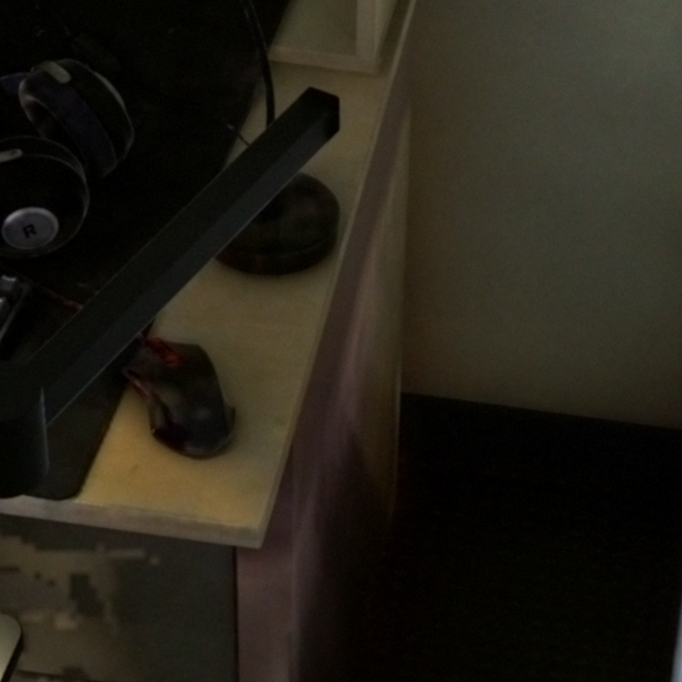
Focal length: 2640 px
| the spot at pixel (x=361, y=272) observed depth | 2.42 m |
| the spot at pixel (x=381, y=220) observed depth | 2.52 m |
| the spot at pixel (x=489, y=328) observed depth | 2.94 m |
